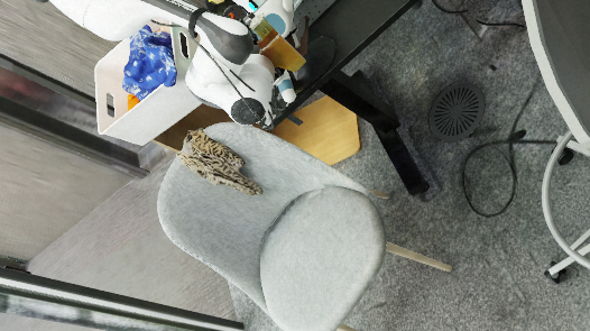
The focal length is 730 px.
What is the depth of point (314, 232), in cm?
218.1
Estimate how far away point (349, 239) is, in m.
2.097
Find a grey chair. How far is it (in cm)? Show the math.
Pixel: (321, 240)
Edges: (248, 296), (344, 175)
Size in the image = √((344 - 248)² + (296 - 175)²) = 154 px
Actual size ≈ 48.2 cm
Depth = focal length × actual size / size in the image = 730 × 48.2 / 154 = 228.5 cm
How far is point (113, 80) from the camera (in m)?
2.491
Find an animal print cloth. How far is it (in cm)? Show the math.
Pixel: (220, 167)
Edges: (184, 140), (258, 195)
Size in the image = √((258 - 184)² + (195 - 140)²) = 92 px
Actual size ≈ 26.4 cm
Depth = focal length × actual size / size in the image = 730 × 26.4 / 92 = 209.5 cm
